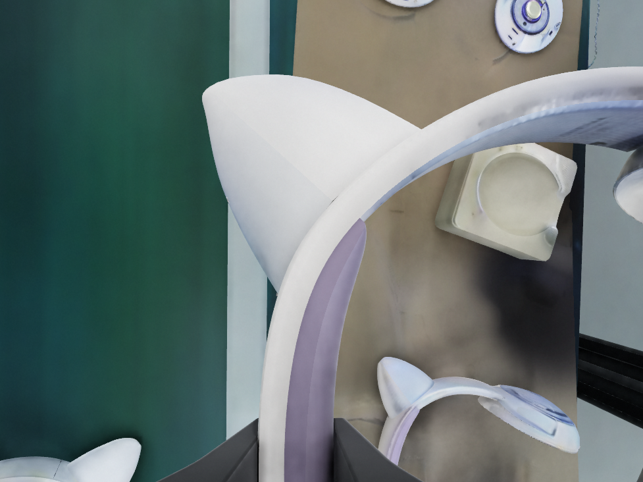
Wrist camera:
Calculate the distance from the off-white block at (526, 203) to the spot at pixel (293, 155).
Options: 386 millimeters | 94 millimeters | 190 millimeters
386 millimeters

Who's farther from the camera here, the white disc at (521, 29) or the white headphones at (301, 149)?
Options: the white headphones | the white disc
the white disc

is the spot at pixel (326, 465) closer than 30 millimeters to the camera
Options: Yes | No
No

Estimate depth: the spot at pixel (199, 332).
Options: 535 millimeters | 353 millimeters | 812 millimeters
353 millimeters

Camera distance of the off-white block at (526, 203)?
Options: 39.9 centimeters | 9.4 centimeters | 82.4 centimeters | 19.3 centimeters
39.9 centimeters

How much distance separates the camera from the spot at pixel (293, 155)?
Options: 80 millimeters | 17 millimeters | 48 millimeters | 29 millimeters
80 millimeters

